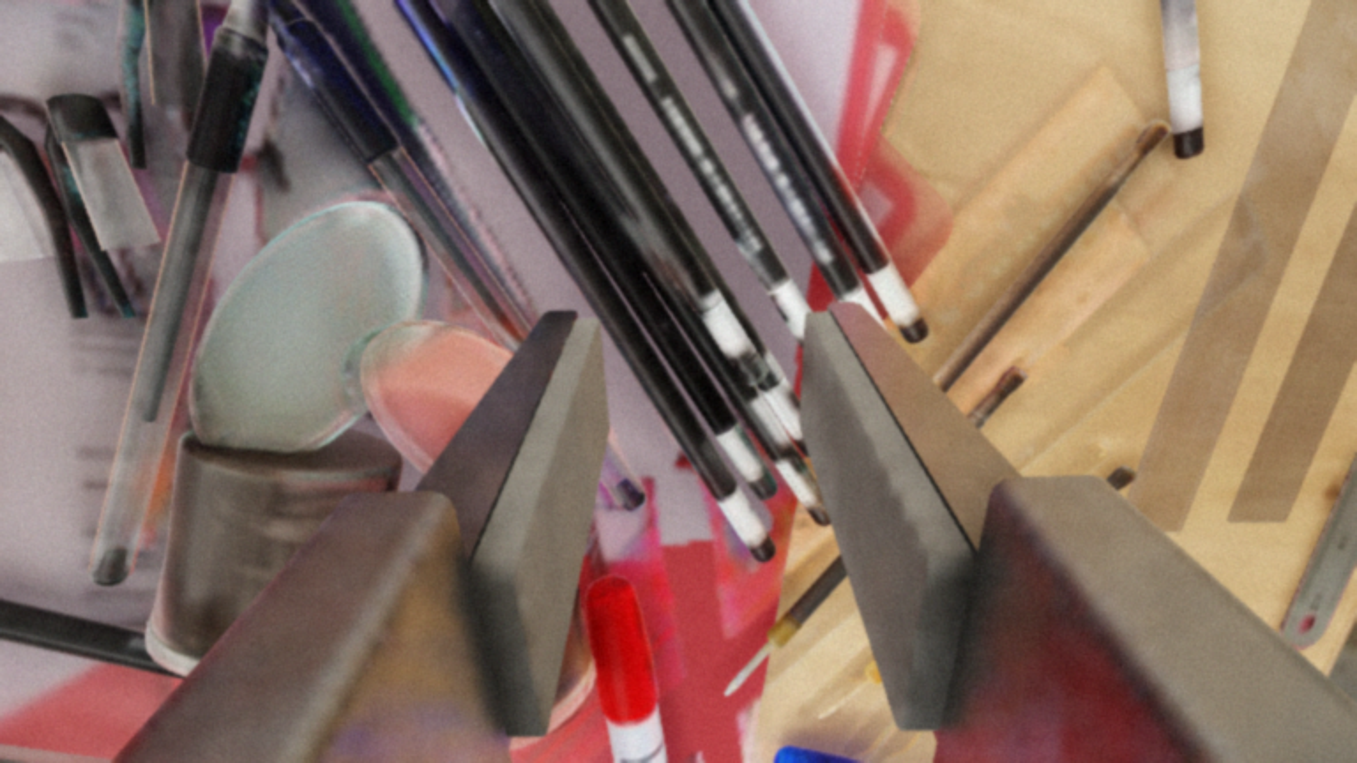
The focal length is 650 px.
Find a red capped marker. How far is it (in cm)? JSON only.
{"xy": [649, 737], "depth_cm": 17.3}
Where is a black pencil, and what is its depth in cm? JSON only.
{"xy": [916, 327], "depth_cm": 17.0}
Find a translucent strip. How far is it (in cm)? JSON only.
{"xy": [1253, 260], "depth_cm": 20.2}
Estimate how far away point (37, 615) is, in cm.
13.9
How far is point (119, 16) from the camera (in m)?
0.120
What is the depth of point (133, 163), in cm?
12.6
